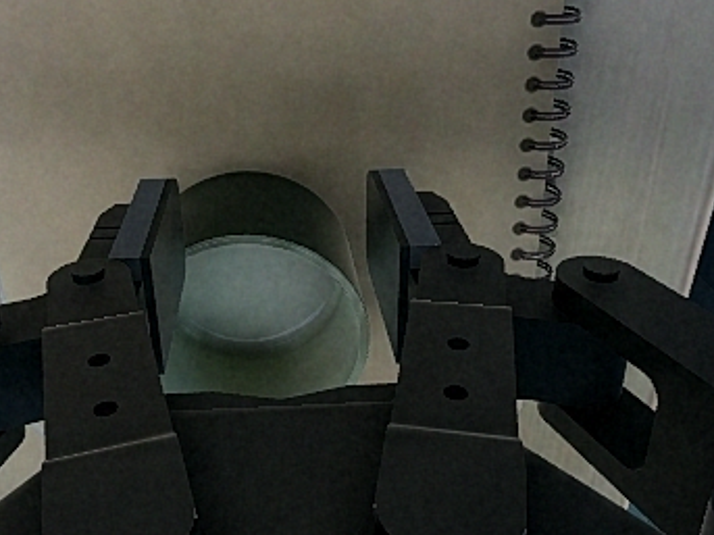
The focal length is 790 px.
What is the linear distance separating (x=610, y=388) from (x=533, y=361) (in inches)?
0.46

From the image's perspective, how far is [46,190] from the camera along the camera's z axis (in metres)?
0.20

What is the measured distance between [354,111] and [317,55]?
0.67 inches

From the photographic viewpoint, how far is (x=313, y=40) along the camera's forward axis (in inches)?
7.45

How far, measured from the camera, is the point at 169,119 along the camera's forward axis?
19.4 centimetres

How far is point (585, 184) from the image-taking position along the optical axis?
230 mm

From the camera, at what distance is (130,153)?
19.7 cm

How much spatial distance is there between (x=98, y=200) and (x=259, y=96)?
0.05 meters

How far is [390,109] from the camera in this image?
200 mm

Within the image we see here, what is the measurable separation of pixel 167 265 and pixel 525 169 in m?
0.11

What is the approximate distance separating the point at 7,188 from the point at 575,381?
0.492ft

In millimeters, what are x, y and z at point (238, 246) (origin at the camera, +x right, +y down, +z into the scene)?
(-31, -6, 206)

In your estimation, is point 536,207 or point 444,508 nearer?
point 444,508

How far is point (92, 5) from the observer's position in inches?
7.05

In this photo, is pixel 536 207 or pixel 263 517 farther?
pixel 536 207

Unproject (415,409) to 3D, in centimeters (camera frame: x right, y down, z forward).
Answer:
(0.6, 1.4, 7.9)

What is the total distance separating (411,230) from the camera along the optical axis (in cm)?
13.0

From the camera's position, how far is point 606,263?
4.51 inches

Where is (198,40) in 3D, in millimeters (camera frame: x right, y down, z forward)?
(-38, -54, 186)
